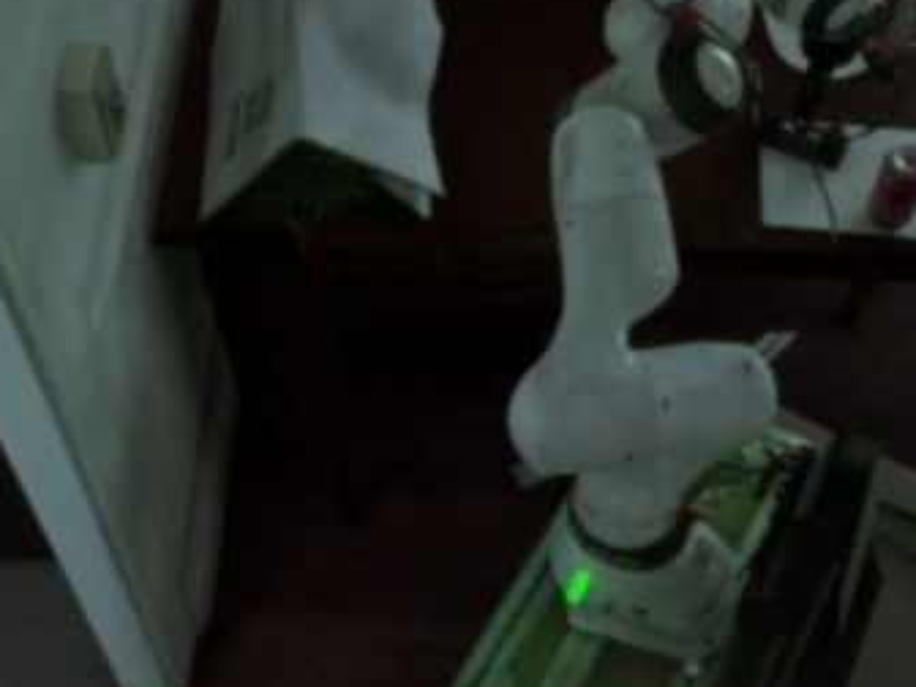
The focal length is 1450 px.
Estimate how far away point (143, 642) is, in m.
2.12
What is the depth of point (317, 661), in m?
2.40
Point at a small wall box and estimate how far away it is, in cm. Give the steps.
Pixel: (85, 134)
Edges: (75, 43), (105, 165)
Span in pixels = sqrt((105 - 75)**2 + (165 - 43)**2) = 126 px
True span ~ 13.7 cm
Depth = focal length * true span / span in pixels = 1450 * 13.7 / 126 = 157.7 cm
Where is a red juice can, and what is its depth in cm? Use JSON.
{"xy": [895, 208], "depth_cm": 196.7}
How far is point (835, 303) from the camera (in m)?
2.89
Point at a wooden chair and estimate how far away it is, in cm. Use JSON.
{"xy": [475, 328], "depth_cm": 205.4}
